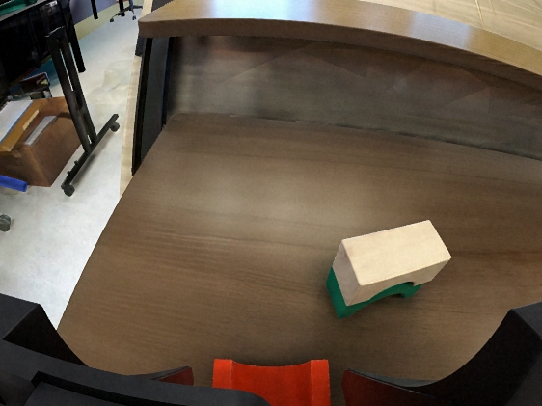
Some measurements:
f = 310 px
Estimate the left/right move needed to align the gripper with the spot at (300,197). (Unit: cm) Just the number. Count right as positive.
2.7

Advance the TCP 1.5 centimeters along its approach direction: would it remain short of the natural wood arch block @ (366,262)? Answer yes or no.
yes

Looking at the fingertips, which is closer: the spot at (265,390) or the spot at (494,262)?
spot at (265,390)

how far left-right is the natural wood arch block @ (366,262) relative to the hand
(Unit: cm) Just the number. Count right as positive.
5.1

